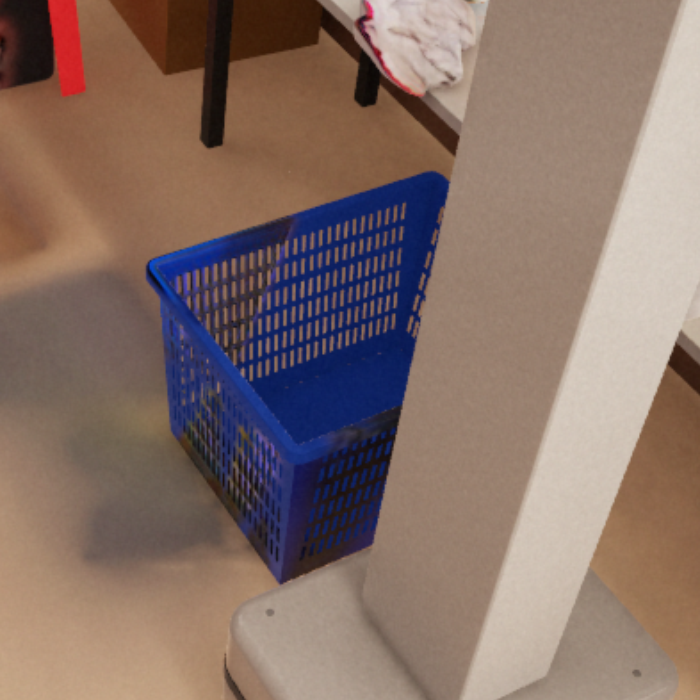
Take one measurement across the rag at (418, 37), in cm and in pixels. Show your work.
Real span ~ 17.7 cm
Opposite edges: (359, 12), (461, 55)
Span in the image = sqrt((461 - 359)**2 + (55 - 12)**2) = 111 px
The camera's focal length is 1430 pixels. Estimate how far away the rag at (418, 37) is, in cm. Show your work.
Distance from the camera = focal length * real span / span in the image = 1430 * 17.7 / 111 = 228.0 cm
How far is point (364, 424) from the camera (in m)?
2.107
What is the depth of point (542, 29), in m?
1.280
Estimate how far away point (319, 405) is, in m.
2.672
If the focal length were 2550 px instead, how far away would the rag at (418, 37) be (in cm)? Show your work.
Distance from the camera = focal length * real span / span in the image = 2550 * 17.7 / 111 = 406.6 cm
